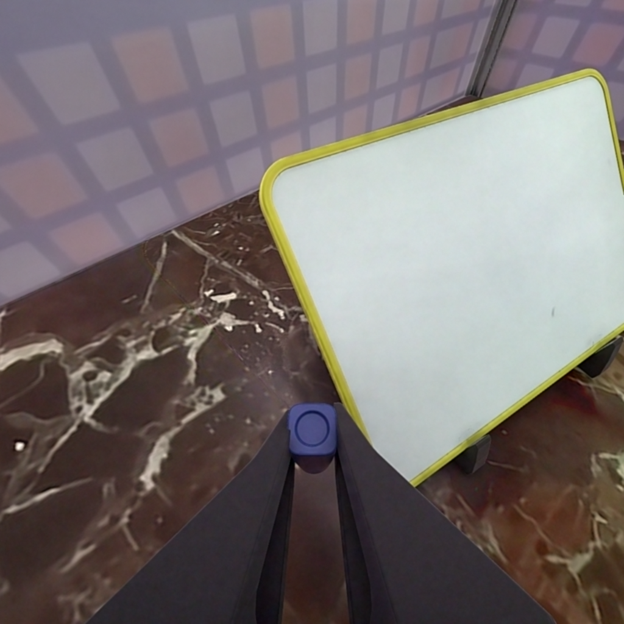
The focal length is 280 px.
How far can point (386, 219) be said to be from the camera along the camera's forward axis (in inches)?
6.64

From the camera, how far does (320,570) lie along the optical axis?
179 mm

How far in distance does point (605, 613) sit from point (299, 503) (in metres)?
0.187

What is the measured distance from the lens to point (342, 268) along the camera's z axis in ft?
0.529

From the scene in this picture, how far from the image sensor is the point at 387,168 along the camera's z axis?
168 millimetres

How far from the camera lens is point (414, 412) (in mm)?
181

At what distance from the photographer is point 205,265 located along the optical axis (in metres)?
0.340

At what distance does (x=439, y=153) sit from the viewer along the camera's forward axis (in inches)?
7.04

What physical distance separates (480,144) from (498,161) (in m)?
0.018

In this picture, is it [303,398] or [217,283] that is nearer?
[303,398]

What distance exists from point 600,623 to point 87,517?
326 mm

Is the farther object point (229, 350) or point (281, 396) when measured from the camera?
point (229, 350)

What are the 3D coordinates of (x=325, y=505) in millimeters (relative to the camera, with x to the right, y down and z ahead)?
(10, 135, 199)

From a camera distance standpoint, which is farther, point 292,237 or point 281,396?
point 281,396

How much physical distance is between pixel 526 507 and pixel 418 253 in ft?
0.622

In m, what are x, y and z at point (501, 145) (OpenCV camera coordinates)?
(0.130, -0.114, 0.195)

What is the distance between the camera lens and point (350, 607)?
0.072 meters

